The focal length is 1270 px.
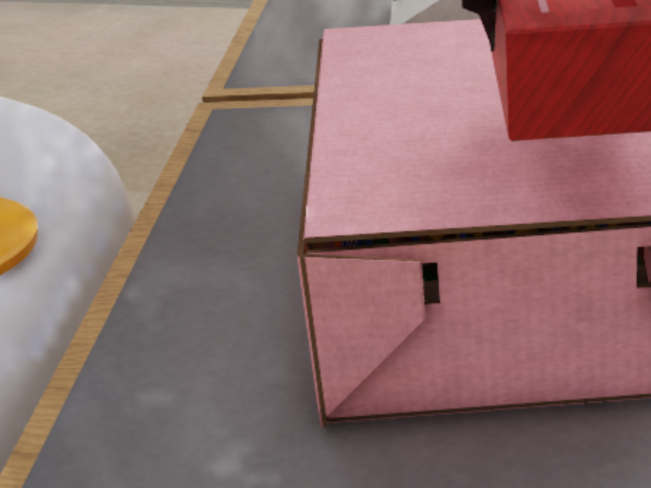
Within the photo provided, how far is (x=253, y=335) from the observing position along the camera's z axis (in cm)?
59.8

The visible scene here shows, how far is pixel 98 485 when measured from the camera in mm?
515

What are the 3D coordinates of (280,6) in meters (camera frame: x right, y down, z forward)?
(-0.035, -0.187, 1.007)

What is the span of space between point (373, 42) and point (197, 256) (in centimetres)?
14.5

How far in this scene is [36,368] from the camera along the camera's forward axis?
2.068 ft

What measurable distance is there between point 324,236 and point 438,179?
62mm

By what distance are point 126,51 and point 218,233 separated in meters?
1.015

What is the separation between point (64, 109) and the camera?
150.4 centimetres

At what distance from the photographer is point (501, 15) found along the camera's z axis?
0.444 meters

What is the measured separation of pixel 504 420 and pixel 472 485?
0.138 feet

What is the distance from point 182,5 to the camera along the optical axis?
1.797 metres

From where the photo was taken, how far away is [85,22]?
1770 mm

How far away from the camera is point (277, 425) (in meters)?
0.536

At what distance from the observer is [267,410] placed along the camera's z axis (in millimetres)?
545

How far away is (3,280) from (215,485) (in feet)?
0.657

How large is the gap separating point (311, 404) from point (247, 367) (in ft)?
0.143

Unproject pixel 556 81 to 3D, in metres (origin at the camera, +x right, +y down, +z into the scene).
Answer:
(0.080, -0.056, 0.435)

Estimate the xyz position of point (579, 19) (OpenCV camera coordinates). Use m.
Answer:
(0.087, -0.077, 0.430)
